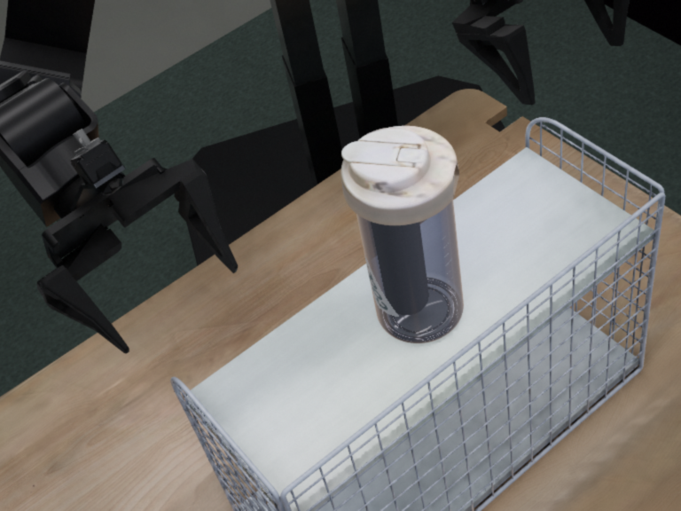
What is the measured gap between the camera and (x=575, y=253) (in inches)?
33.46

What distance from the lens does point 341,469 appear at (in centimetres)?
75.2

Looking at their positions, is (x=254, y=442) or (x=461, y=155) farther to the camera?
(x=461, y=155)

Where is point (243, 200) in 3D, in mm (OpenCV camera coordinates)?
(-176, -99, 1838)

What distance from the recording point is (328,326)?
840mm

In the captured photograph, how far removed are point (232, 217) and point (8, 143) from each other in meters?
1.062

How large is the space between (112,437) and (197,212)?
1.229 feet

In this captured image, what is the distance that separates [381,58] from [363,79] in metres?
0.041

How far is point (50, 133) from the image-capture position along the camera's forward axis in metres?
0.767

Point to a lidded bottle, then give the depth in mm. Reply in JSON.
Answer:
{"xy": [394, 182], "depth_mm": 685}

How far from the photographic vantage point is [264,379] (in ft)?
2.677

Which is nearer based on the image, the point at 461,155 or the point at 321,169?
the point at 461,155

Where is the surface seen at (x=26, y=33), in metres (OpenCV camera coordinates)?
(-0.331, -0.234, 1.073)

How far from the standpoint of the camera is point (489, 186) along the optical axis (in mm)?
915

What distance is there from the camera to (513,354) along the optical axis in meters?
1.025

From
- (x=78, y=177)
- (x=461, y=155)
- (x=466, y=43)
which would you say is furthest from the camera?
(x=461, y=155)

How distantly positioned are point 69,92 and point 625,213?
0.470 meters

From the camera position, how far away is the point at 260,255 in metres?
1.183
